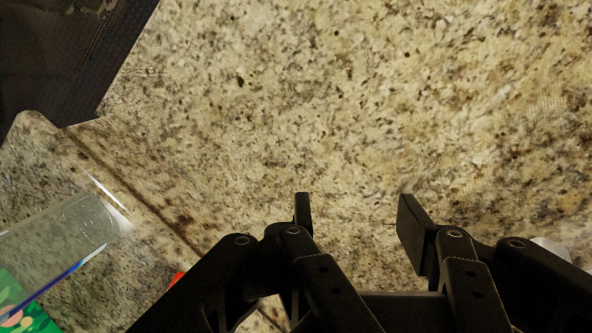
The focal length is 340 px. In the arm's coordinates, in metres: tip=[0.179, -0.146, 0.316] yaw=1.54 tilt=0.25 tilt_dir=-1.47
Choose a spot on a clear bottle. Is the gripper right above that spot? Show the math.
Clear bottle: at (47, 242)
Where the gripper would land: (370, 118)
Error right in the picture ~ -0.251 m
Error up in the picture ~ -0.086 m
Picture right, in the arm's axes = (cos(yaw), sin(yaw)) = (cos(1.54), sin(1.54)) = (0.031, 1.000)
Picture up, in the arm's axes = (-sin(yaw), cos(yaw)) = (-1.000, 0.031)
Move = error right * picture right + error up * picture up = -0.251 * (0.031, 1.000) + (-0.086) * (-1.000, 0.031) = (0.078, -0.254) m
Target = tip + move = (0.179, -0.146) + (0.078, -0.254) = (0.257, -0.400) m
Distance to move = sqrt(0.078**2 + (-0.254)**2) = 0.266 m
Lined up (within 0.02 m)? 0.266 >= 0.02, so no
